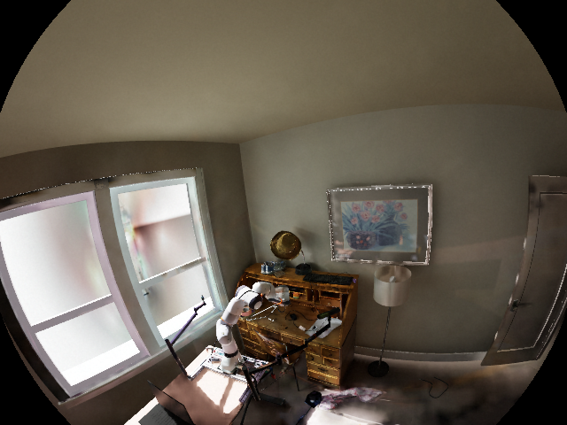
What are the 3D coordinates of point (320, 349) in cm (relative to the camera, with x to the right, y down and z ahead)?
(32.3, 120.3, 152.6)

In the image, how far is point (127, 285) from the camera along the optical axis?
3.926 feet

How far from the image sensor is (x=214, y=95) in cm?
93.6

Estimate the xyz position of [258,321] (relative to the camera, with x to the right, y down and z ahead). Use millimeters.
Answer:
(-259, 1124, 1913)

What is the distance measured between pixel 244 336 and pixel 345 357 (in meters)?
1.19

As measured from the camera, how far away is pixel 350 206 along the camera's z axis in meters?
1.75

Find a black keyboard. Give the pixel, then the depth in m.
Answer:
[344,280], 1.710 m

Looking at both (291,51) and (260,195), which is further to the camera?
(260,195)

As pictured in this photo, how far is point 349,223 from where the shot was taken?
178.5cm

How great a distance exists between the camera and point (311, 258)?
209.9cm

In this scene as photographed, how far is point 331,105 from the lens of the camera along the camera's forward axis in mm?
1339

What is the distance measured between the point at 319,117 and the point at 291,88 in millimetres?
678

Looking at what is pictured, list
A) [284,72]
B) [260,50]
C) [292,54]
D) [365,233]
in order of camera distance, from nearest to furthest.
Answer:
[260,50], [292,54], [284,72], [365,233]

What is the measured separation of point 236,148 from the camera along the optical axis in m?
2.29

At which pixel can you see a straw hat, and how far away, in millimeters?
(291, 246), 1864 millimeters

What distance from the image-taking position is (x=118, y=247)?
3.846 feet

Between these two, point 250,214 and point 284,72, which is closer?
point 284,72

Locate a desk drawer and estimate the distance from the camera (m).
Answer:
(256,347), 2.028 m

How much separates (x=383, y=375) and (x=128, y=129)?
3145mm

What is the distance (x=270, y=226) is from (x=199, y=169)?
98.1cm
